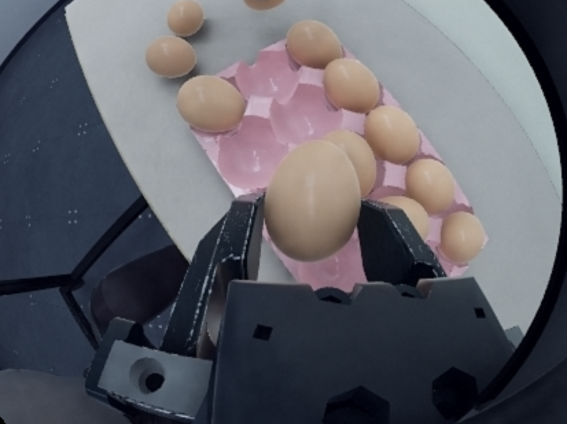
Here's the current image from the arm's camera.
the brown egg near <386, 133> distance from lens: 6 inches
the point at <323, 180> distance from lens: 3 inches
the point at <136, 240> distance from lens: 38 inches
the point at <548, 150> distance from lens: 8 inches
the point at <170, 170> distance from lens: 7 inches
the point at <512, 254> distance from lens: 7 inches
